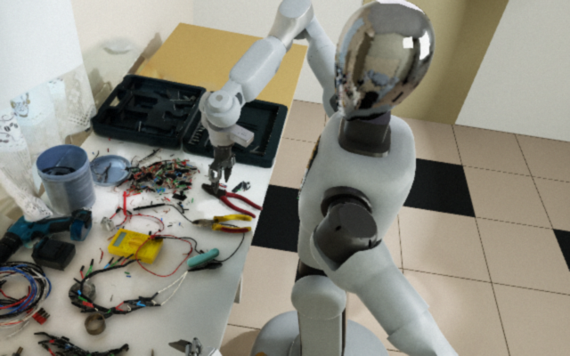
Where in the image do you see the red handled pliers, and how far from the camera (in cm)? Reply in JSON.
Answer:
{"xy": [207, 190], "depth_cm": 148.3}

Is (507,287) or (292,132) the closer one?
(507,287)

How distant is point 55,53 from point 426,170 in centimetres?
234.9

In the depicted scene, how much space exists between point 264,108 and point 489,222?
1680 millimetres

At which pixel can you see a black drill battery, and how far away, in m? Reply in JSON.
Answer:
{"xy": [43, 255], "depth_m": 1.209}

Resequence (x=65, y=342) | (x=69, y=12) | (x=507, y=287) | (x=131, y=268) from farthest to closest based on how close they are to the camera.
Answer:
(x=507, y=287), (x=69, y=12), (x=131, y=268), (x=65, y=342)

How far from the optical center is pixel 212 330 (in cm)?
115.7

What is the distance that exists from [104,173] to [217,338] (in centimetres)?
67.5

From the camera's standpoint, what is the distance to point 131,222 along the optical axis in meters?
1.375

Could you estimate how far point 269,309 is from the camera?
2.200 m

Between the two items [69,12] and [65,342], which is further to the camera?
[69,12]

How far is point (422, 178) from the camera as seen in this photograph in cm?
299.5

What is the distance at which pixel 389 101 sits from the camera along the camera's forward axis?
870mm

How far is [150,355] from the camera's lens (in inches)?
43.13

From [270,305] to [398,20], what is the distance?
66.46 inches

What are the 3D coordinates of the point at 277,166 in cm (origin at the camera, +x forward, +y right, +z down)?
(292.7, -4.7, -6.9)

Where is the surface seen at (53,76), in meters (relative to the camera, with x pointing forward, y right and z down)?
(1.348, -0.659, -0.291)

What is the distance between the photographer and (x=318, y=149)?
3.357ft

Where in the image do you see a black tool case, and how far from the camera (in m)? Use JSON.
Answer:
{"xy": [170, 124], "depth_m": 1.656}

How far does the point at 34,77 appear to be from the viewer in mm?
1293
